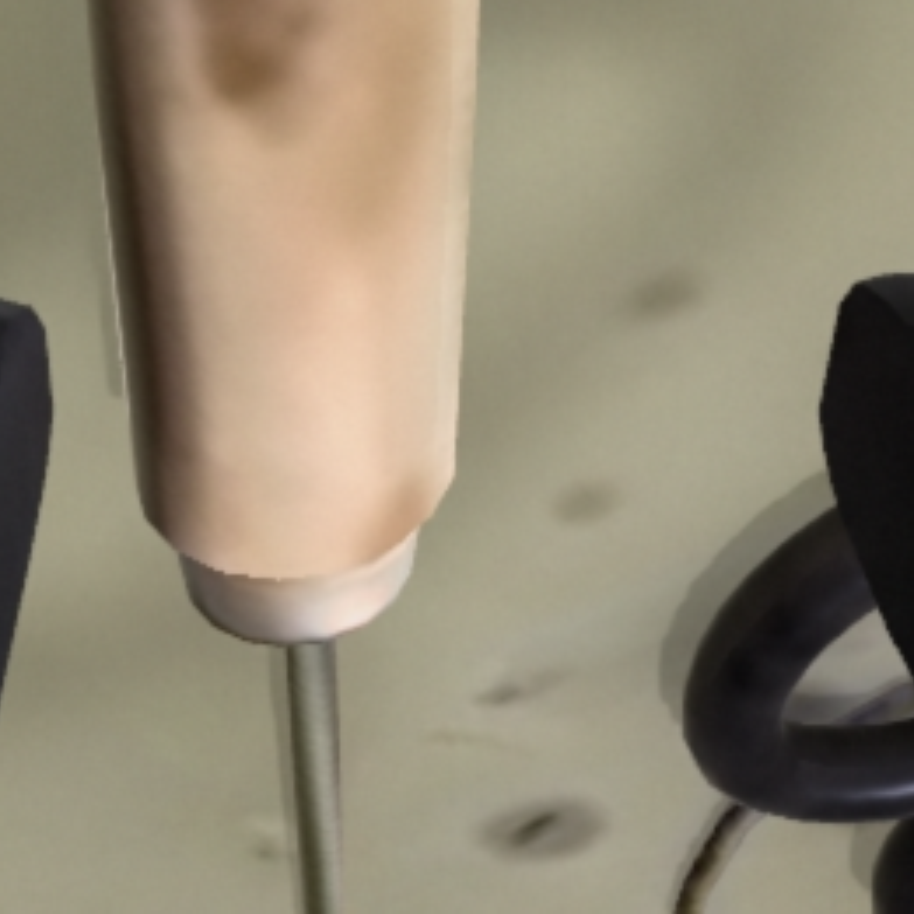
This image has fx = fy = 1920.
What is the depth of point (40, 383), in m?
0.087
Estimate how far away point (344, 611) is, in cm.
14.1
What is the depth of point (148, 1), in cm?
10.8
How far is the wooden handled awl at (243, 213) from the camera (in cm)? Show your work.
Actual size: about 2.3 cm
Endpoints: (105, 213), (469, 213)
Apparent size = 469 - 105 = 364 px
Distance = focal length * actual size / apparent size = 1920 * 2.3 / 364 = 12.1 cm
